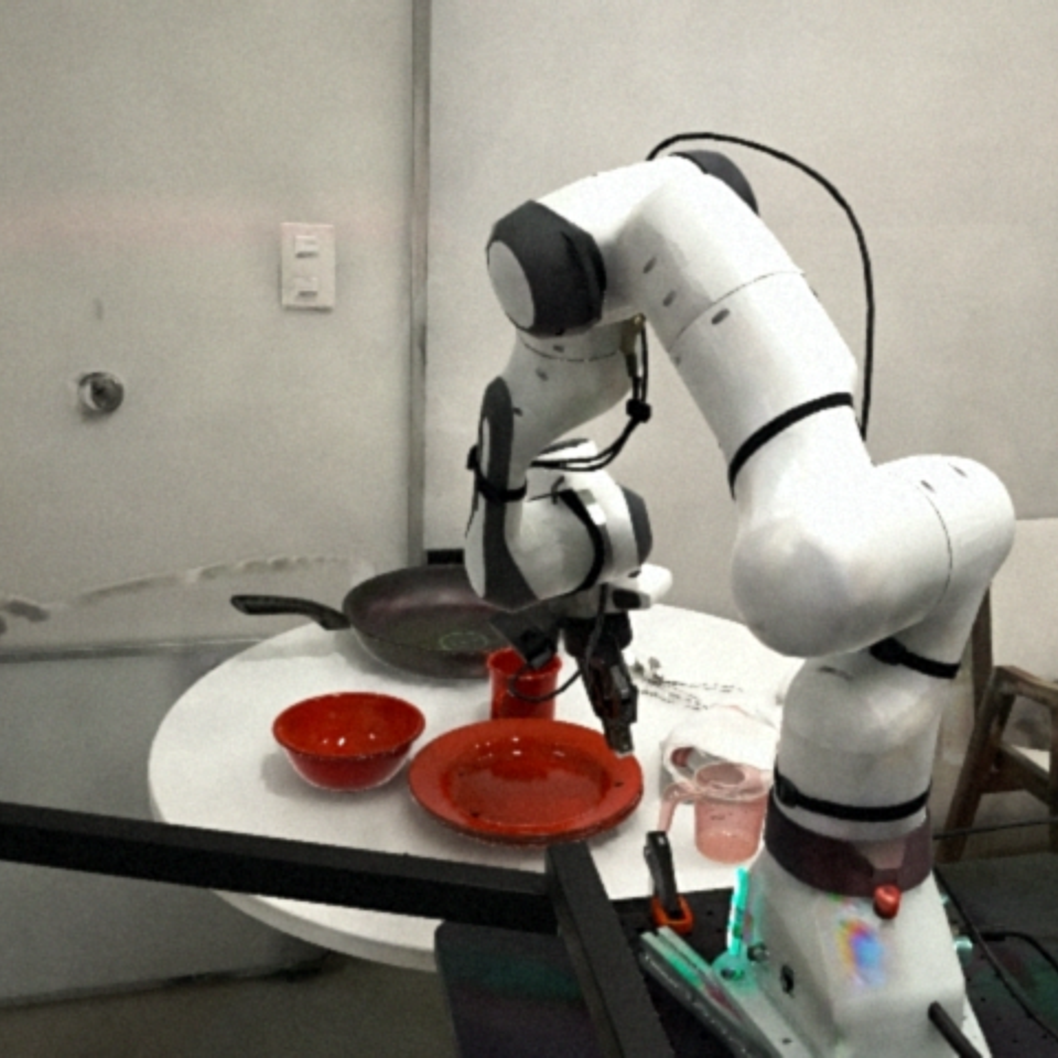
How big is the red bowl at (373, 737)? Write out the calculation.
True span ≈ 14.5 cm
Opposite edges: (277, 742), (413, 742)
Span in pixels = 413 - 277 = 136 px
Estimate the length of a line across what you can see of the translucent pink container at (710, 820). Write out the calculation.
True span ≈ 10.4 cm
Opposite edges: (703, 856), (723, 760)
Span in pixels = √((723 - 703)² + (856 - 760)²) = 98 px
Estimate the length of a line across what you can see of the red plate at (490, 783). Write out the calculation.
True span ≈ 25.7 cm
Opposite edges: (408, 779), (643, 779)
Span in pixels = 643 - 408 = 235 px
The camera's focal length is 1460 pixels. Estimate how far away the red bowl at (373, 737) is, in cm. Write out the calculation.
Depth = focal length · true span / span in pixels = 1460 · 14.5 / 136 = 155.7 cm
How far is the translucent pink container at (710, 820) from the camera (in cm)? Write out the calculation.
Depth = focal length · true span / span in pixels = 1460 · 10.4 / 98 = 154.9 cm
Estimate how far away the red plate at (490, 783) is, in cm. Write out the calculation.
Depth = focal length · true span / span in pixels = 1460 · 25.7 / 235 = 159.7 cm
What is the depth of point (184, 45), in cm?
201.5
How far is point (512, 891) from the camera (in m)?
0.762
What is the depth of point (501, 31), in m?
2.130
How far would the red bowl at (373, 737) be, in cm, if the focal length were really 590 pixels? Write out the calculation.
Depth = focal length · true span / span in pixels = 590 · 14.5 / 136 = 62.9 cm
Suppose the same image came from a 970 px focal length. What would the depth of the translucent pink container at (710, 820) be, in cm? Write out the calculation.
Depth = focal length · true span / span in pixels = 970 · 10.4 / 98 = 102.9 cm
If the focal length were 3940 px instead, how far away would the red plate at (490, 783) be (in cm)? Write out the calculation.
Depth = focal length · true span / span in pixels = 3940 · 25.7 / 235 = 430.9 cm
